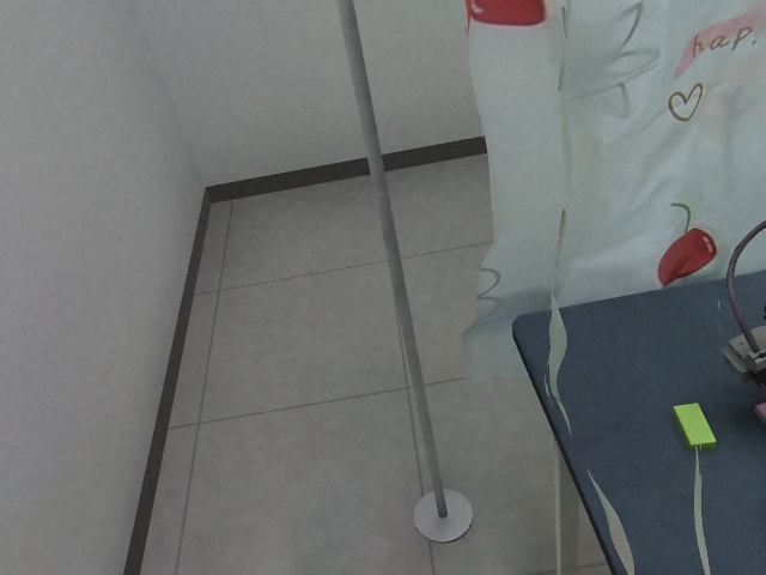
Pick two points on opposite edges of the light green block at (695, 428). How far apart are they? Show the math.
Physical size ≈ 6.3 cm
Edge pixels: (684, 404), (704, 449)
Apparent size = √((704 − 684)² + (449 − 404)²) = 49 px
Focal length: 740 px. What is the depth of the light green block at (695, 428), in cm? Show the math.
Distance from the camera = focal length × physical size / apparent size = 740 × 6.3 / 49 = 95.1 cm
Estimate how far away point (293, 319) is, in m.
2.371
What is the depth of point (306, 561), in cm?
169.9
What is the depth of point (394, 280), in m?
1.266
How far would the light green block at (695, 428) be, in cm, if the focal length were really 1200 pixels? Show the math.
Distance from the camera = focal length × physical size / apparent size = 1200 × 6.3 / 49 = 154.3 cm
